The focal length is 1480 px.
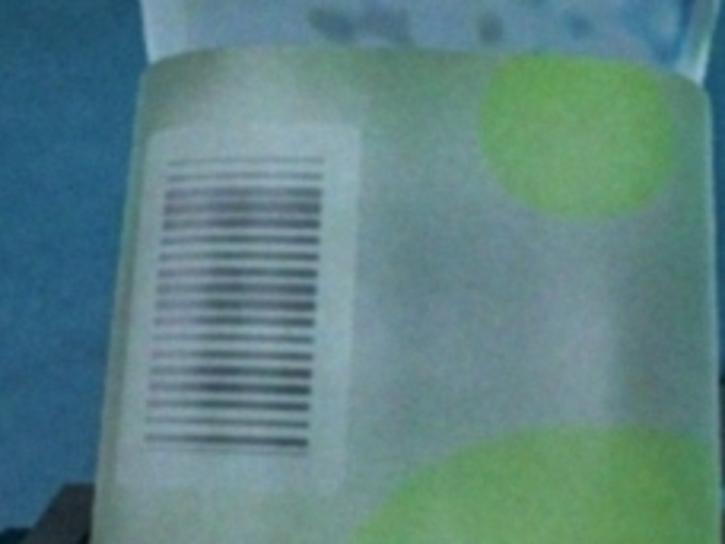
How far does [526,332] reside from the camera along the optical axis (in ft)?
0.405

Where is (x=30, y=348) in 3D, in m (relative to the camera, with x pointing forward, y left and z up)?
(0.326, 0.072, -0.016)

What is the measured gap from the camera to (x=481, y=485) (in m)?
0.122

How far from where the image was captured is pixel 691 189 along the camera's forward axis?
0.131m

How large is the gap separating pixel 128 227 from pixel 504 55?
37mm

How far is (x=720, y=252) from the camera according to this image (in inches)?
12.25

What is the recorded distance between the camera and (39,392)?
345 millimetres

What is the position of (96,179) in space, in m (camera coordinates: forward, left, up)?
(0.271, 0.048, 0.017)

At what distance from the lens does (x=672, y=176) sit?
0.423 ft

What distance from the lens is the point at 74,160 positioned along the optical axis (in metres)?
0.265

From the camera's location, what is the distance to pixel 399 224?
0.125m
